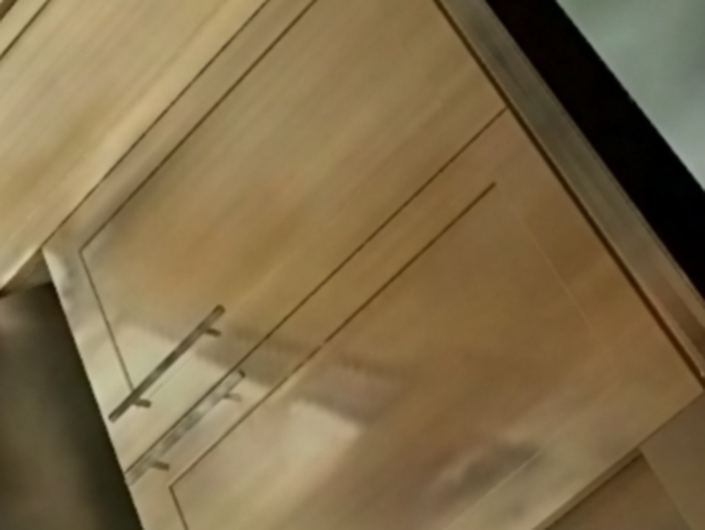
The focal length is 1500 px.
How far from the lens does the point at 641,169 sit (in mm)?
1804

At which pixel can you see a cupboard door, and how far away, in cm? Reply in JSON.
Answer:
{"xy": [87, 73], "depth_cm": 205.6}

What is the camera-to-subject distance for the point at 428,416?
1.549 m

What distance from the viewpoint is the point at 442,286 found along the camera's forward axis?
1576 mm

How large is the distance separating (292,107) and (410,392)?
0.404 meters

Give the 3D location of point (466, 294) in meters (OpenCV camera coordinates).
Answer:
(0.116, 0.029, 1.554)

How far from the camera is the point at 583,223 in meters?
1.479

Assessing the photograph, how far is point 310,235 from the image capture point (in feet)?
5.618

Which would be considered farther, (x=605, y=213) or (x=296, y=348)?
(x=296, y=348)

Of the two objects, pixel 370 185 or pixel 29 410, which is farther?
pixel 29 410

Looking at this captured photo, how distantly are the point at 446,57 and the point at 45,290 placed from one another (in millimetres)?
711

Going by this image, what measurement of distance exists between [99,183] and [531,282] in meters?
0.702

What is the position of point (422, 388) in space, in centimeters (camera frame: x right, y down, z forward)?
(7.1, 12.6, 156.2)

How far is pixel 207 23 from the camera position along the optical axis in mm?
1908

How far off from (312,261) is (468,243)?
208 millimetres

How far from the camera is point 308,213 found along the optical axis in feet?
5.652

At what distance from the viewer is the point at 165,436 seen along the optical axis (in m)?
1.775
